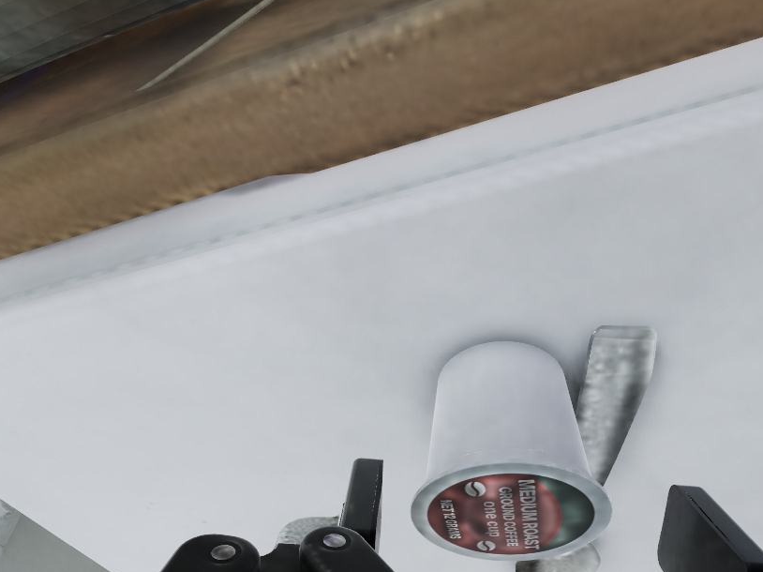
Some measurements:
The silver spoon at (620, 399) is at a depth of eighteen centimetres.
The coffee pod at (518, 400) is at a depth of sixteen centimetres.
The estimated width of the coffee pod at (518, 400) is four centimetres.
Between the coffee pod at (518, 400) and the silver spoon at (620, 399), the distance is four centimetres.
